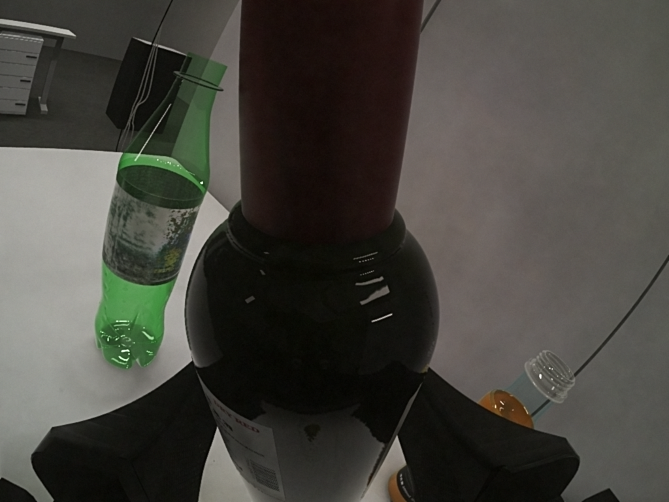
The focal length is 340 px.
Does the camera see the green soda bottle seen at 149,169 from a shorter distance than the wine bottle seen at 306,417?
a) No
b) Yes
a)
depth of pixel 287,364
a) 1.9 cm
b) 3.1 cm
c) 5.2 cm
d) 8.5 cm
c)
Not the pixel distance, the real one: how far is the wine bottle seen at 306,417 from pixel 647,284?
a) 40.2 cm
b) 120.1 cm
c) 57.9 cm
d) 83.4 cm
a)
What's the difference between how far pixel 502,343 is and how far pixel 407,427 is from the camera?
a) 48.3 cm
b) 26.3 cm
b)
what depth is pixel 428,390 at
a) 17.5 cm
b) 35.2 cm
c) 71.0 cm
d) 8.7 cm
d)
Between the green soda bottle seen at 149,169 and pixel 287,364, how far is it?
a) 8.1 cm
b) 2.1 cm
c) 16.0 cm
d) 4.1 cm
c)
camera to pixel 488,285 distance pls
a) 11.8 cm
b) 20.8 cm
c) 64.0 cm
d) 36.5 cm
d)
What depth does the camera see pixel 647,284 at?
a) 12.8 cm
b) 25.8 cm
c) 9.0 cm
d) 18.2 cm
b)
